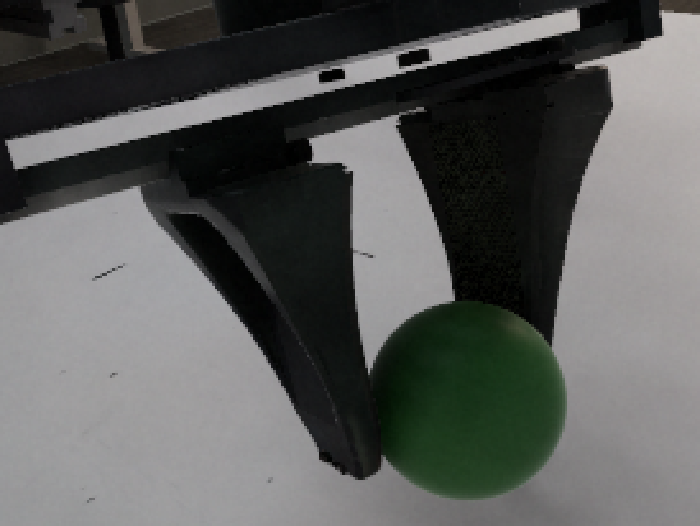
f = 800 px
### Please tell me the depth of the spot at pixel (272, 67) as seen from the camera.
13.6cm

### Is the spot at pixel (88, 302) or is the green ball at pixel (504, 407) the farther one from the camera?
the spot at pixel (88, 302)

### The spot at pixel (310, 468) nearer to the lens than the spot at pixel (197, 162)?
no

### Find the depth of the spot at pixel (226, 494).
20.9cm

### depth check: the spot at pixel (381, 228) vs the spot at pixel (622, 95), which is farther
the spot at pixel (622, 95)

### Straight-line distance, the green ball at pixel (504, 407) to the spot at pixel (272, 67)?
7.8cm

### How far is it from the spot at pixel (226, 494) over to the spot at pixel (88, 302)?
12.2cm

